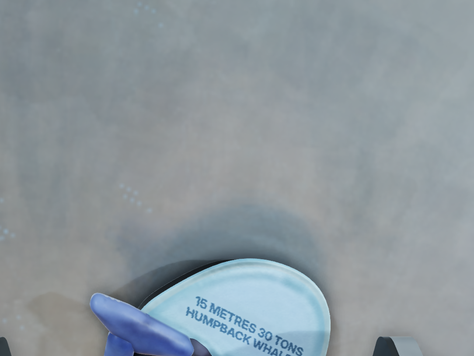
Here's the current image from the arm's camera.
To line the gripper up with point (4, 118), it needs to move 0.039 meters left.
The gripper's remaining advance to be level with point (322, 123) is 0.012 meters.
The side offset from the fingertips to point (322, 123) works out to 0.027 meters right.
The distance from the fingertips to point (236, 213) is 0.034 meters.
The along-axis distance from the fingertips to point (4, 118) works out to 0.013 meters.
